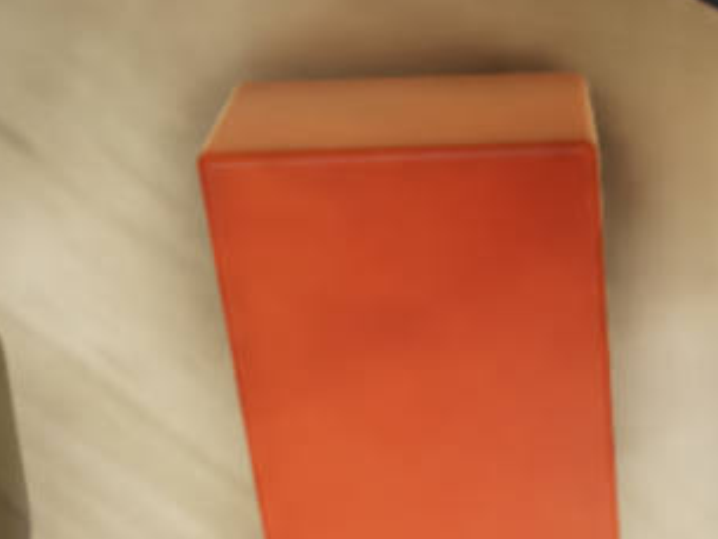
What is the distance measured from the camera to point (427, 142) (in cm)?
11.1

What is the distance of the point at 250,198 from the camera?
113mm

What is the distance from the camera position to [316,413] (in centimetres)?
11.9

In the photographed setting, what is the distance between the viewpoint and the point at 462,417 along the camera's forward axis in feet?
0.388

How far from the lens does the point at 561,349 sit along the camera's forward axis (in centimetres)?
11.5

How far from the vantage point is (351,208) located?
11.2cm

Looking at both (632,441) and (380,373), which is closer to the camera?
(380,373)

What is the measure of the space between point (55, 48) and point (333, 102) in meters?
0.025

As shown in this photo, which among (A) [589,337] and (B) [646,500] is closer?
(A) [589,337]

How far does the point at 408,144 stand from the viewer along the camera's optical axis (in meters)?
0.111

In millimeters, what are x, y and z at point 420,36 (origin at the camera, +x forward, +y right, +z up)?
(127, 5, 19)

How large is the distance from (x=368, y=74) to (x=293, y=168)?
2.0 centimetres

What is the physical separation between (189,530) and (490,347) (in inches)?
1.77

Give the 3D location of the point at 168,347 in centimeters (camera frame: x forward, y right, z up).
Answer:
(14.0, -1.7, -0.7)

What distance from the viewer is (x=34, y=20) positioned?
0.129m

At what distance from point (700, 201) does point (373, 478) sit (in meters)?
0.037

